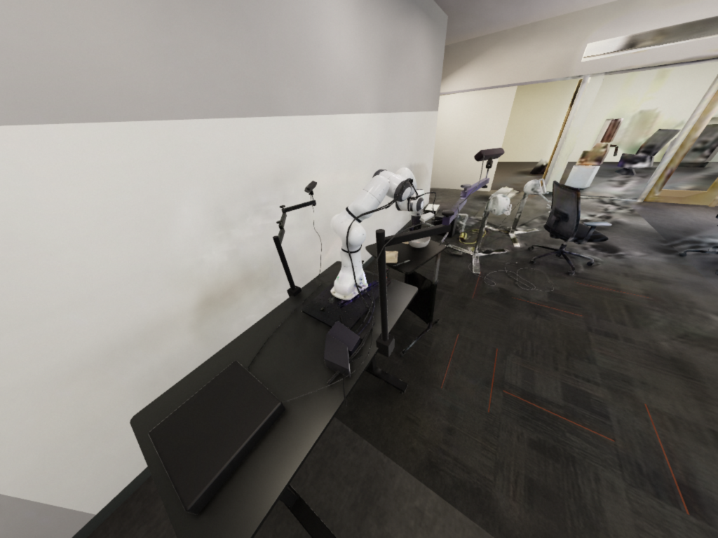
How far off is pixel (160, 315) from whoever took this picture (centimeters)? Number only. 122.8
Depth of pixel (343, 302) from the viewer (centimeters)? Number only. 111.2
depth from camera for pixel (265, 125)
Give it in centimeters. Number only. 145.7
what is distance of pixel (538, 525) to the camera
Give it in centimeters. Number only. 110.4
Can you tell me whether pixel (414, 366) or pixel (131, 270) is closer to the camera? pixel (131, 270)
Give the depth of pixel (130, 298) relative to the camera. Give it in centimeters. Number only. 110.5
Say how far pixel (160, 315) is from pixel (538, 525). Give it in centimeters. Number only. 235.8
